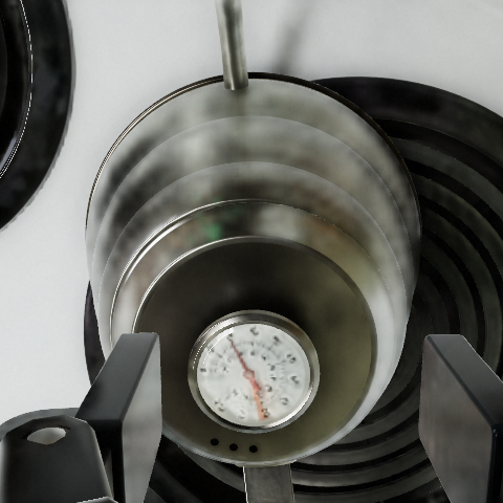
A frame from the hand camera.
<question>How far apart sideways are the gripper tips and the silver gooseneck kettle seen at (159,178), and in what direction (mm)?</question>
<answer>Left: 37 millimeters.</answer>
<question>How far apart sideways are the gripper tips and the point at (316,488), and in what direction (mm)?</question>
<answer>Right: 28 millimeters.</answer>
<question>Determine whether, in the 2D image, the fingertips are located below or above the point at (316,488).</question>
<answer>Above.</answer>
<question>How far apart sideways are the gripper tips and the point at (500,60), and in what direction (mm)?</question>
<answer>Right: 97 millimeters.</answer>
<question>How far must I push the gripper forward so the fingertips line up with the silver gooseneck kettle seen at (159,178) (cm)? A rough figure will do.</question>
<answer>9 centimeters.</answer>
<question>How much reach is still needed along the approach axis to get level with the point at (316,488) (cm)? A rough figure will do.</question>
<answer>20 centimeters.</answer>
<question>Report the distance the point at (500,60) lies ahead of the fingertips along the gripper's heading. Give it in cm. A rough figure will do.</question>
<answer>17 centimeters.</answer>
